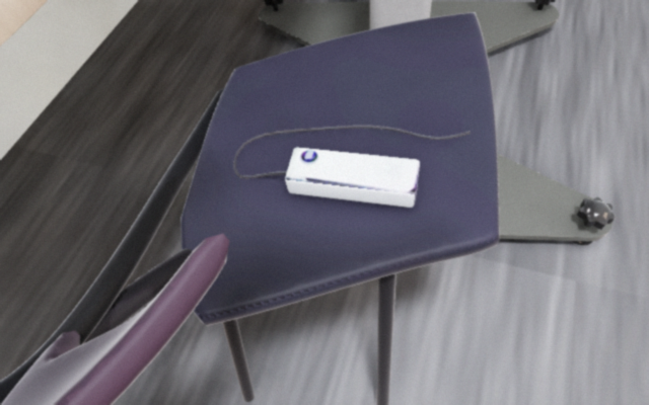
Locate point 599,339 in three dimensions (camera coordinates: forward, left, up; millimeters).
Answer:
(888, -506, -252)

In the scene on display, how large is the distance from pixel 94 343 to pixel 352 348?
64.2cm

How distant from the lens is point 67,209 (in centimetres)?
114.8

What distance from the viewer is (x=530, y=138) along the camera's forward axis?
116.1 cm

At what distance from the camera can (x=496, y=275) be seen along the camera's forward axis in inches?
38.28

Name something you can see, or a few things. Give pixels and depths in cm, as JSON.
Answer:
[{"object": "white power bank", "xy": [387, 188], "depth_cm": 55.2}]

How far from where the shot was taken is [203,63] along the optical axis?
1407 mm

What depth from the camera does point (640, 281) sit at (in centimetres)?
94.3

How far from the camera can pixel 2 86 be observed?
47.75 inches

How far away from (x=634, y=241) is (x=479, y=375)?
443 millimetres

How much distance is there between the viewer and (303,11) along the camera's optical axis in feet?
4.713

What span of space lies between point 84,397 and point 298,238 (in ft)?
1.072

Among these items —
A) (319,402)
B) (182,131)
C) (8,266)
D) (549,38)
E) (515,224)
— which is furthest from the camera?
(549,38)

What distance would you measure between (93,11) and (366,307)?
1.197m

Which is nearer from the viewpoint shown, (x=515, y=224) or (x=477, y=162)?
(x=477, y=162)

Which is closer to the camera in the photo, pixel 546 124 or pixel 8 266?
pixel 8 266

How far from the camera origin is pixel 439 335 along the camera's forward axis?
0.914 m

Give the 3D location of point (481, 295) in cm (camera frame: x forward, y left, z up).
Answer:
(95.2, -30.9, -18.3)
